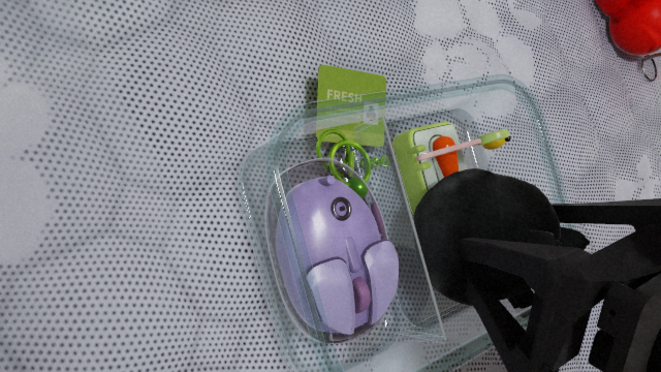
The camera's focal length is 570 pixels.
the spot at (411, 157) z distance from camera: 320 millimeters
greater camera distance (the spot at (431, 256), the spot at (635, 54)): the spot at (635, 54)
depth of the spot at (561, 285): 216 millimeters
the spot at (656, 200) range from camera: 283 millimeters
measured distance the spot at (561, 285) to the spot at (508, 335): 50 millimeters
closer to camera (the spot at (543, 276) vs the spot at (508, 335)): the spot at (543, 276)
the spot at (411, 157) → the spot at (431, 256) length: 63 millimeters
